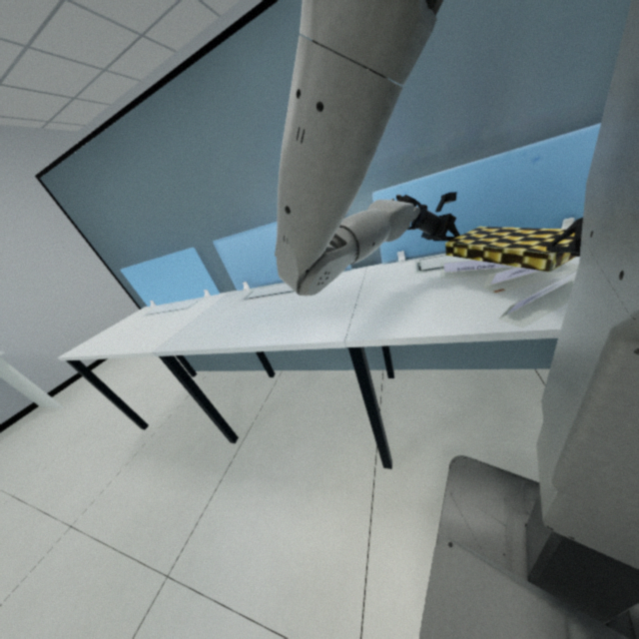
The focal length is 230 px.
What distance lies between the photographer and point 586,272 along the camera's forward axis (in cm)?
25.6

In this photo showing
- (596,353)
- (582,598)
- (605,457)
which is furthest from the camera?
(582,598)

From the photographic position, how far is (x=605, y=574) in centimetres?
37.7

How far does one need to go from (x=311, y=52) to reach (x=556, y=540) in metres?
0.78

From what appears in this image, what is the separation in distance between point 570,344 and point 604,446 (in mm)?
112

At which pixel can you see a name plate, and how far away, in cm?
[560, 295], 57.6 cm

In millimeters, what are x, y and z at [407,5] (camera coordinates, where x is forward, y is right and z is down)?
(174, 67, -238)

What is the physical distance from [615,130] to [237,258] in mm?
1342

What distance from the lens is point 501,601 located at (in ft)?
1.37

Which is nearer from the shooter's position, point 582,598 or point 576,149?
point 582,598

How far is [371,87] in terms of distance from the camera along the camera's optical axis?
0.21m

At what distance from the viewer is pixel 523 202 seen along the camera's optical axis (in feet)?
2.74

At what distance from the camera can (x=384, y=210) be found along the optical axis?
0.58 m

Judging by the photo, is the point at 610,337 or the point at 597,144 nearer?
the point at 610,337

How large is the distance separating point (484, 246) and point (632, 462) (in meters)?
0.55

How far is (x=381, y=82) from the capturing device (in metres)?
0.21

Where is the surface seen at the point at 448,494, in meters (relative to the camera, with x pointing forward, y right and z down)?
(0.706, 0.399, 0.541)

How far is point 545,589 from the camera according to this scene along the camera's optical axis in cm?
50.7
